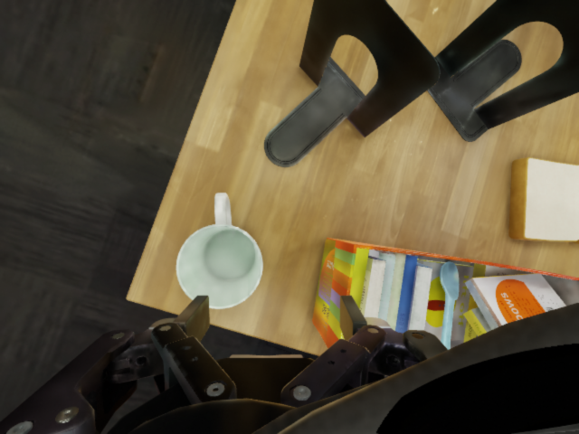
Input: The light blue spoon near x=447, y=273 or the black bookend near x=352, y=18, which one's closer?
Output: The black bookend
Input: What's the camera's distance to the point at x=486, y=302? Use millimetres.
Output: 268mm
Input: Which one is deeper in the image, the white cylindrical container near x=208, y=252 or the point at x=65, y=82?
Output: The point at x=65, y=82
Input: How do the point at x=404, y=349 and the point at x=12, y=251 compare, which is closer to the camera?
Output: The point at x=404, y=349
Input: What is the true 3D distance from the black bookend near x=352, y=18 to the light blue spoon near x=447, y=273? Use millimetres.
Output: 275mm
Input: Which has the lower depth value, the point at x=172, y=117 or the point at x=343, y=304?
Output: The point at x=343, y=304
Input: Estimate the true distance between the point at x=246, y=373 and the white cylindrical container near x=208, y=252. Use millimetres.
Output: 225mm
